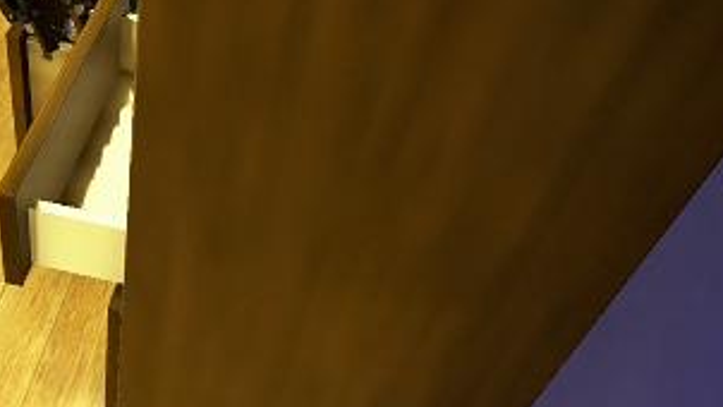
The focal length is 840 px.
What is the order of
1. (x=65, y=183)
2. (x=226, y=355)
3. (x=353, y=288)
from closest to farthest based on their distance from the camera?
(x=353, y=288)
(x=226, y=355)
(x=65, y=183)

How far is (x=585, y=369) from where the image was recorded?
0.666m

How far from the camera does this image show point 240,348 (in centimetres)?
74.1

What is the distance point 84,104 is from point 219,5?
37.0cm

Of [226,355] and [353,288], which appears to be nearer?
[353,288]

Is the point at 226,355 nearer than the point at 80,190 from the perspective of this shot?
Yes

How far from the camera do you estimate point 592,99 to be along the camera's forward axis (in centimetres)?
52.5

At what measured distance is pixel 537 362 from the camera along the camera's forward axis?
2.351 ft

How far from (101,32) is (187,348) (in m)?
0.324

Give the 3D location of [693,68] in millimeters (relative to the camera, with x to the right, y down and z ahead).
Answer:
(186, -76, 505)

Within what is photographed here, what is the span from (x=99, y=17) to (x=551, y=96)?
0.492 m

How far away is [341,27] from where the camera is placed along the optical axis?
0.500m

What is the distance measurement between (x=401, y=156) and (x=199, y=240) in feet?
0.585

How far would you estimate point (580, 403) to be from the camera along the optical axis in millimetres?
660

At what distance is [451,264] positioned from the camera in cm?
63.9

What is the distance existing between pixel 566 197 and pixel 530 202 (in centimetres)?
2.3

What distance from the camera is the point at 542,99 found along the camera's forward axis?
1.729 ft

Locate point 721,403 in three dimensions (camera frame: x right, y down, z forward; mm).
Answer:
(194, 109, 484)

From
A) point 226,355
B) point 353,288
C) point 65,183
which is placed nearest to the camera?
point 353,288

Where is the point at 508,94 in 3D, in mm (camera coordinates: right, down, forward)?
(88, -66, 526)

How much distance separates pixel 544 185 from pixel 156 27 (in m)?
0.272

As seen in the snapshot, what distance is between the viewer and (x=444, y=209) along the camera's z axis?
59.9cm
